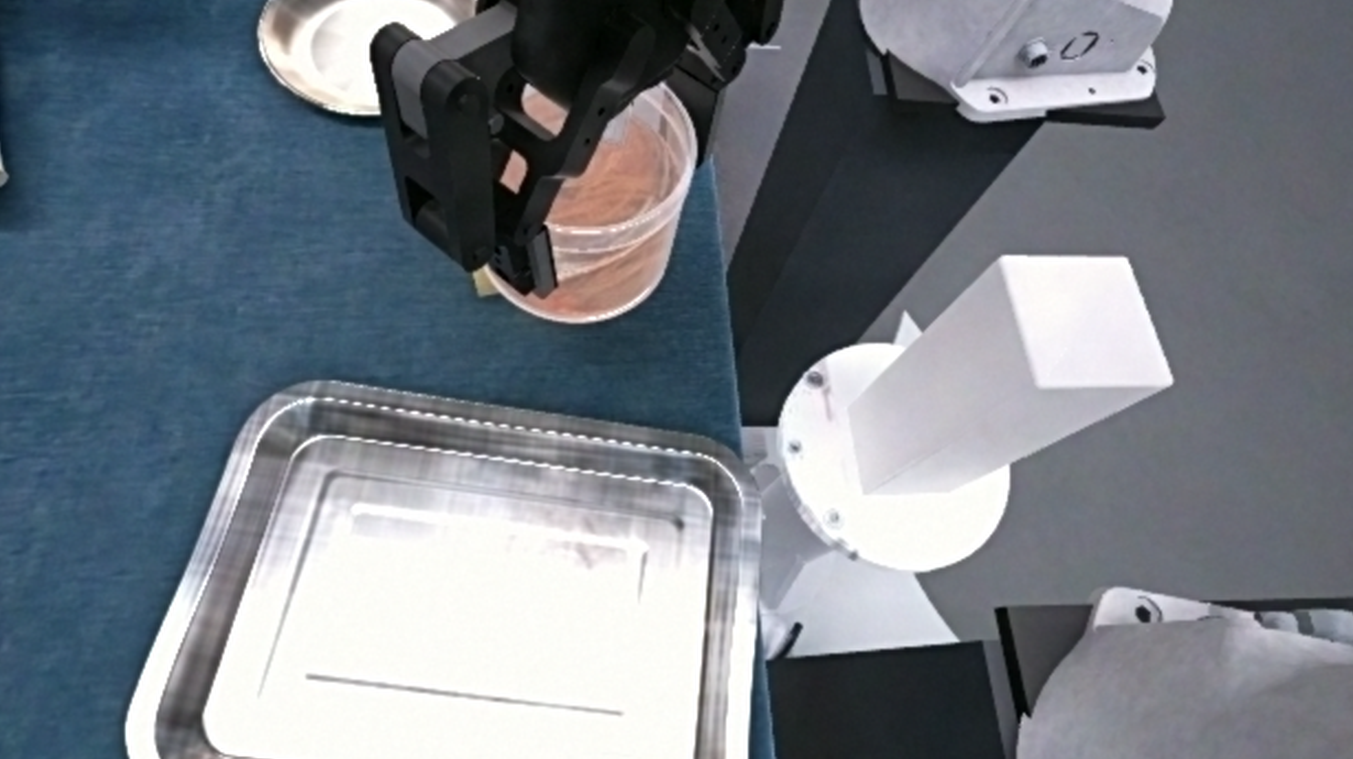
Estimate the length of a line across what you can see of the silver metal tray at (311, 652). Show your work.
True size ≈ 25.0 cm
Opposite edges: (178, 589), (751, 674)
Size in pixels = √((751 − 178)² + (674 − 589)²) = 579 px
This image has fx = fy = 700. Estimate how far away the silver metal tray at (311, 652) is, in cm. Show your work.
Distance from the camera = focal length × true size / size in pixels = 700 × 25.0 / 579 = 30.2 cm
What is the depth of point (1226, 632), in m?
0.28
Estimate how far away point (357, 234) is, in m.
0.39
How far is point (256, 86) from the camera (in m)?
0.42
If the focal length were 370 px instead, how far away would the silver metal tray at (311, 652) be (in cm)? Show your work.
Distance from the camera = focal length × true size / size in pixels = 370 × 25.0 / 579 = 16.0 cm
